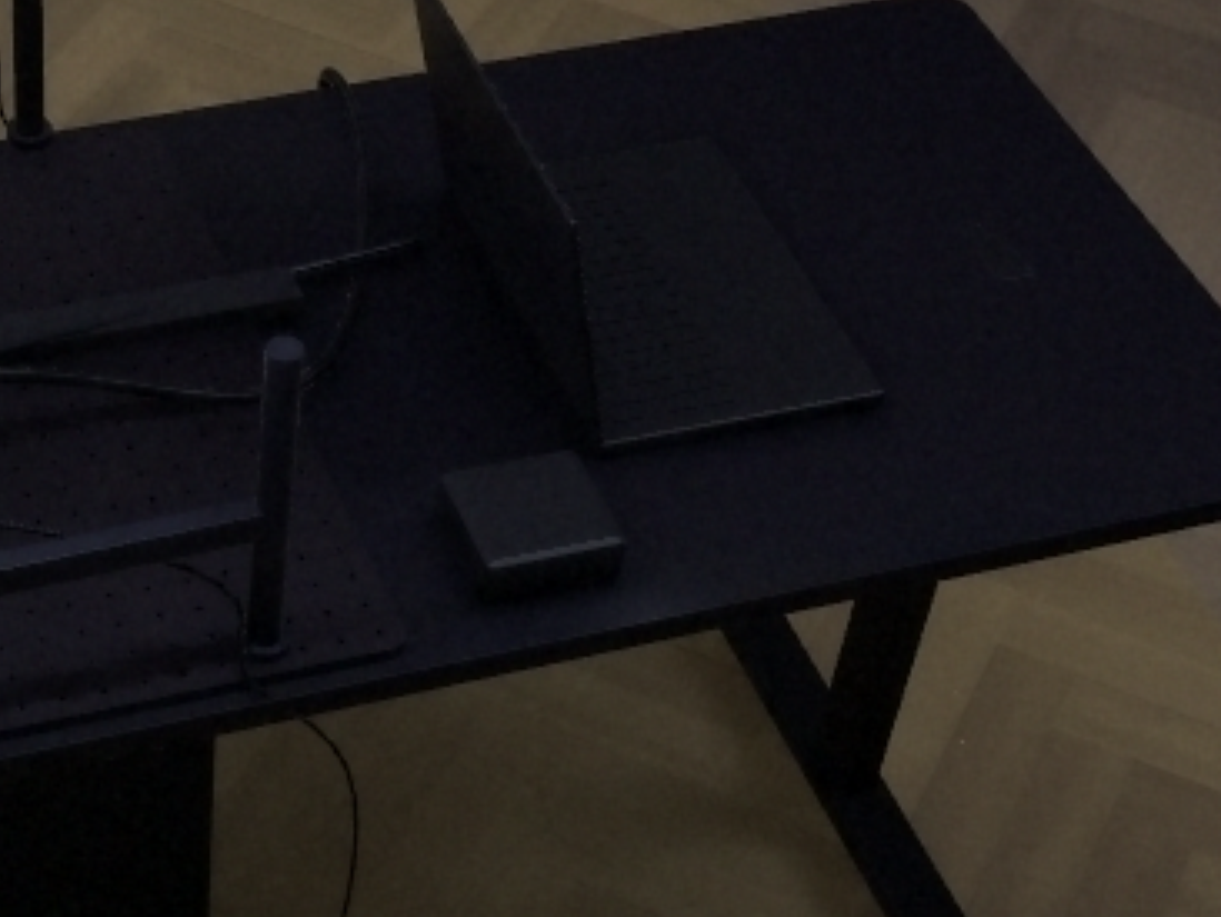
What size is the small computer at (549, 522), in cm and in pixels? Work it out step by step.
Real size ~ 12.1 cm
Endpoints: (450, 543), (609, 511)
Size in the image = sqrt((609 - 450)**2 + (543 - 511)**2) = 162 px
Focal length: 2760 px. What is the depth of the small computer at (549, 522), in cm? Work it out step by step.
Distance from the camera = focal length * real size / size in the image = 2760 * 12.1 / 162 = 206.1 cm
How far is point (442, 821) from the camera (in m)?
2.892
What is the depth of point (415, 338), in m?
2.252
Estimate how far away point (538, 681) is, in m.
3.025
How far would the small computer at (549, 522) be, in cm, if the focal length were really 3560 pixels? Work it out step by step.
Distance from the camera = focal length * real size / size in the image = 3560 * 12.1 / 162 = 265.9 cm
